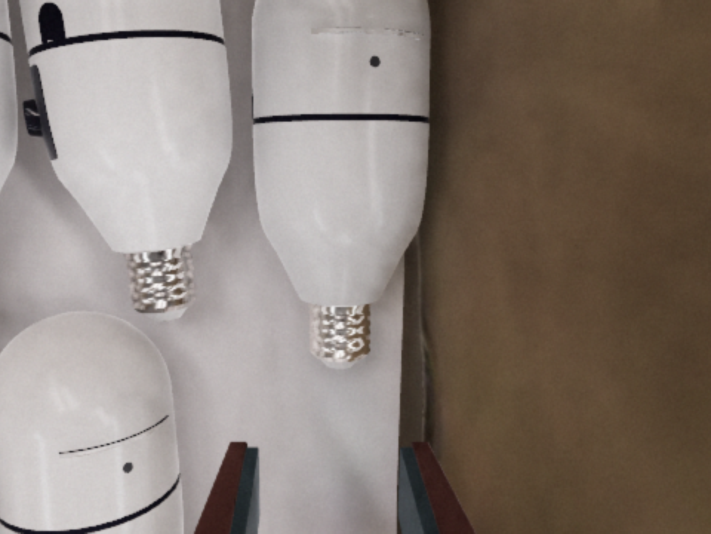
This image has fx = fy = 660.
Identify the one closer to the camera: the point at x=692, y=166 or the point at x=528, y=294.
The point at x=692, y=166.
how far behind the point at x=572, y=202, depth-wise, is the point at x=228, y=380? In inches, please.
About 3.4 inches.
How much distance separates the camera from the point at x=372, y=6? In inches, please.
About 8.4 inches.
